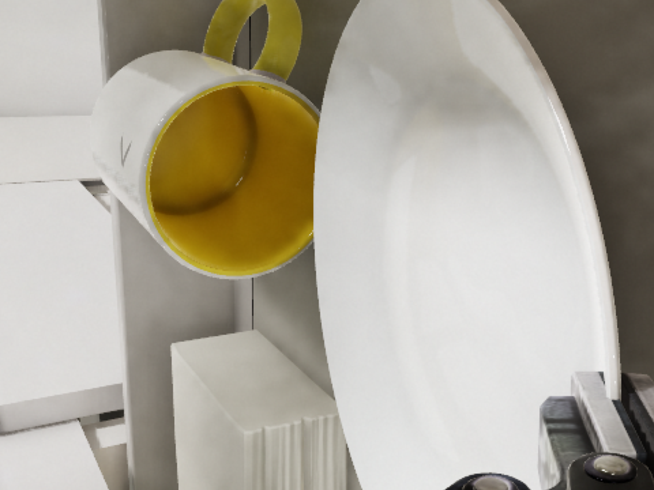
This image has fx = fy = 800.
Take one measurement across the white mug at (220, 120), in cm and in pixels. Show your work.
Real size ≈ 10.8 cm
Edges: (170, 50), (310, 244)
Size in pixels = √((310 - 170)² + (244 - 50)²) = 239 px
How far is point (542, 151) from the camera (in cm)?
18.6
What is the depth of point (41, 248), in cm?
73.2
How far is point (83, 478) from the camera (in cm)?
42.3
